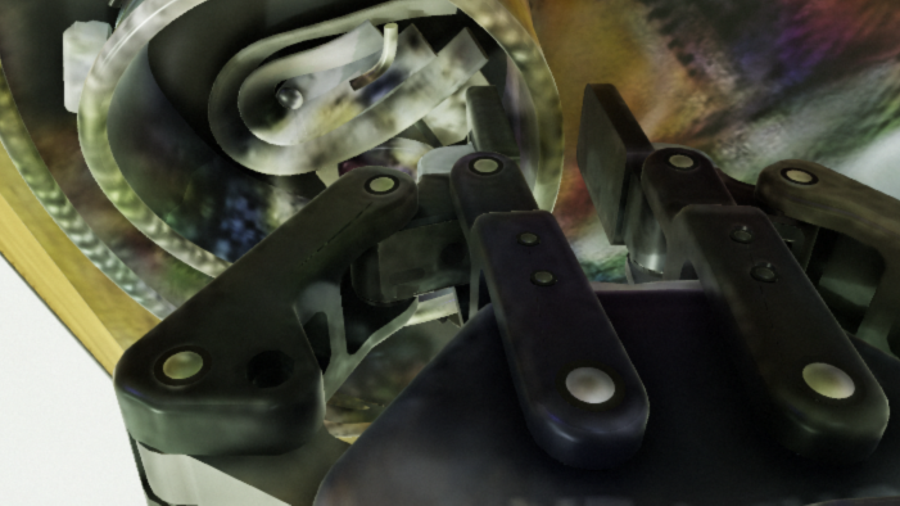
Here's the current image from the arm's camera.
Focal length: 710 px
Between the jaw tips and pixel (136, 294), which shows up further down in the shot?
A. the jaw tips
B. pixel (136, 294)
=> B
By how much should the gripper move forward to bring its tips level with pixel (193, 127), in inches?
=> 0.8 inches.
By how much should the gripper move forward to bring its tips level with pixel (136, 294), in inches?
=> 0.4 inches.
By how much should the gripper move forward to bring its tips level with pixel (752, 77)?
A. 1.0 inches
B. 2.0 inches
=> A
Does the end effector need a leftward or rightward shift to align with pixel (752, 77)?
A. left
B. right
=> B
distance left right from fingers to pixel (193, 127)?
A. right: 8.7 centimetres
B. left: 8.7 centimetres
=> B
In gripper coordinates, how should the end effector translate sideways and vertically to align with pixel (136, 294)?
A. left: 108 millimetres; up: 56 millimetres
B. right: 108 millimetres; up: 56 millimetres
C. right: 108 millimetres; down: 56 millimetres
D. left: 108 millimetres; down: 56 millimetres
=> D
